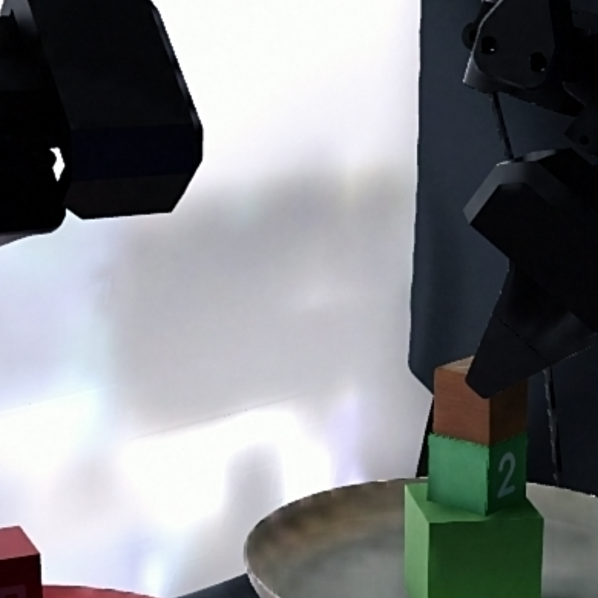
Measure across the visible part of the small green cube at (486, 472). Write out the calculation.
Physical span ≈ 4.2 cm
Edges: (427, 471), (525, 474)
Span in the image = √((525 − 427)² + (474 − 471)²) = 98 px
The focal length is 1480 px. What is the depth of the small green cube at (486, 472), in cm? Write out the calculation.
Depth = focal length × physical span / span in the image = 1480 × 4.2 / 98 = 63.4 cm
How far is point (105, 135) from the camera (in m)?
0.37
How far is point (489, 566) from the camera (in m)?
0.62
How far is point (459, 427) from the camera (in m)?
0.62
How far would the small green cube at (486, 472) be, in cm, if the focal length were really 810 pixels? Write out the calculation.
Depth = focal length × physical span / span in the image = 810 × 4.2 / 98 = 34.7 cm
